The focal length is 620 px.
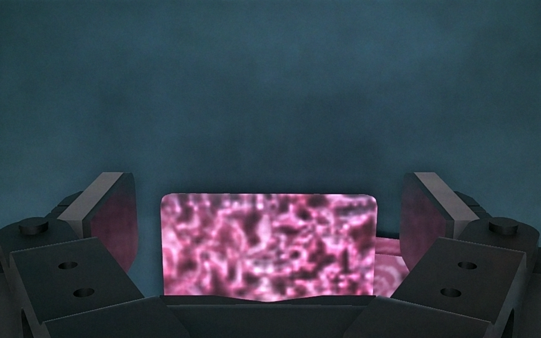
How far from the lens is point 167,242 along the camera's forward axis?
0.166 m

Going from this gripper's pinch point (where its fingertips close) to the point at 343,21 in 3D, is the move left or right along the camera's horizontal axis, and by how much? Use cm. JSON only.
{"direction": "right", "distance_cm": 1.9}

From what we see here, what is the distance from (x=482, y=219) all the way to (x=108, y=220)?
0.074 meters

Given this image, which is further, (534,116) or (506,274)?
(534,116)

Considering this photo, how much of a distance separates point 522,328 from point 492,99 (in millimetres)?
74

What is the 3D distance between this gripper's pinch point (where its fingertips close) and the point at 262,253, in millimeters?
17

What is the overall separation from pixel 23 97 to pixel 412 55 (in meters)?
0.102

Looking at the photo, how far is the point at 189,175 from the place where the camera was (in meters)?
0.169

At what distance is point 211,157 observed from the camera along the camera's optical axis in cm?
16.7

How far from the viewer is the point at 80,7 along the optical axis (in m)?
0.157

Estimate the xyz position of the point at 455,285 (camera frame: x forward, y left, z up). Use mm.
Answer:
(76, -23, -14)

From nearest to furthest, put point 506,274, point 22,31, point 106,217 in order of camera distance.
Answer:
point 506,274 < point 106,217 < point 22,31

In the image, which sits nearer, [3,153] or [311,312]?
[311,312]

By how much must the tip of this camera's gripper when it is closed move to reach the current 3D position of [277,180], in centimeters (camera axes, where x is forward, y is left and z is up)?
(1.5, -0.2, 0.7)

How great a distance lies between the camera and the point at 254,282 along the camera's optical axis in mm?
169

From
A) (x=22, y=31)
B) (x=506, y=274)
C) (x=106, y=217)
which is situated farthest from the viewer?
(x=22, y=31)

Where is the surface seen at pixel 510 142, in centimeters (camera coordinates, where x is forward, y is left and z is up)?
(16.6, -6.4, 0.7)

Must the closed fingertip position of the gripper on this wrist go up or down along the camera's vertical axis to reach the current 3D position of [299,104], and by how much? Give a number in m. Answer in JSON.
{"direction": "up", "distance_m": 0.027}

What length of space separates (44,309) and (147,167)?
3.90 inches

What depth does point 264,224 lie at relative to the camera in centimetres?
16.4

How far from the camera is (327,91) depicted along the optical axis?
6.40 inches

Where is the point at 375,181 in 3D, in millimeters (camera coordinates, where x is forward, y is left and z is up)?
(169, -29, -4)

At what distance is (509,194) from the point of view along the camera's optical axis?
0.170 m

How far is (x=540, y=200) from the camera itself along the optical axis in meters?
0.170

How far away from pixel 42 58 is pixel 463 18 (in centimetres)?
10.9

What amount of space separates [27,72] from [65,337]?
0.386ft

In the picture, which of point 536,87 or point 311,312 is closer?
point 311,312
